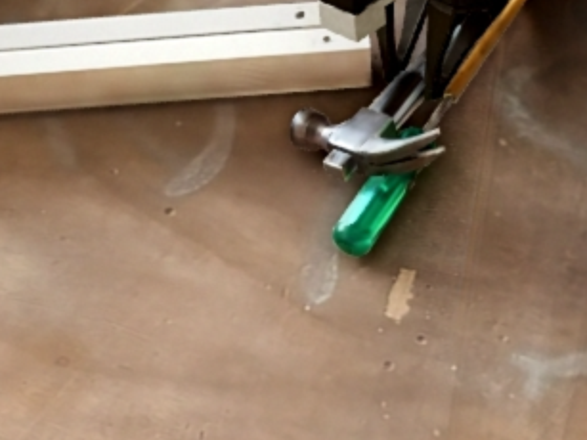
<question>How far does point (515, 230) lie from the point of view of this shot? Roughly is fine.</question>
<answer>Roughly 1.4 meters from the viewpoint.</answer>
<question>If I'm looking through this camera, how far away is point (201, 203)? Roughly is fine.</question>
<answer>Roughly 1.4 meters from the viewpoint.</answer>
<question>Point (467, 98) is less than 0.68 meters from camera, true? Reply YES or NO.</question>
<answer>NO</answer>
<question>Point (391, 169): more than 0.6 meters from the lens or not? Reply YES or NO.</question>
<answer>YES</answer>
